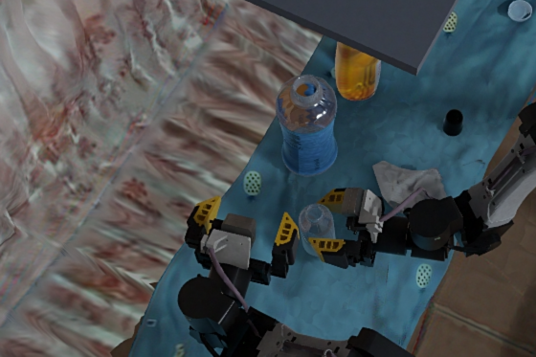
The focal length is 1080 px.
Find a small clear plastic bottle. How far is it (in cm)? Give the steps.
Position in the image: (308, 224)
Edges: (300, 232), (333, 226)
Size in the image = √((333 - 300)² + (232 - 226)²) = 34 px
True size ≈ 5.0 cm
Distance from the camera = focal length · true size / size in the image = 1080 · 5.0 / 34 = 158.8 cm
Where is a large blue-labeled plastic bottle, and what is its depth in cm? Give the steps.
Position in the image: (306, 120)
Edges: (281, 126), (333, 125)
Size in the image = √((333 - 281)² + (126 - 125)²) = 52 px
True size ≈ 7.9 cm
Distance from the camera = focal length · true size / size in the image = 1080 · 7.9 / 52 = 164.1 cm
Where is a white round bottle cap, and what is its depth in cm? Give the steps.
Position in the image: (513, 12)
Edges: (508, 11), (531, 11)
Size in the image = 531 - 508 = 23 px
True size ≈ 4.0 cm
Distance from the camera = focal length · true size / size in the image = 1080 · 4.0 / 23 = 187.8 cm
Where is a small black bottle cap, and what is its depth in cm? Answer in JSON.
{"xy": [450, 128], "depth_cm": 173.0}
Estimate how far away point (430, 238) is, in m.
1.474
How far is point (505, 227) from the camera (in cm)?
154.4
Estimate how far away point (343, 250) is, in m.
1.550
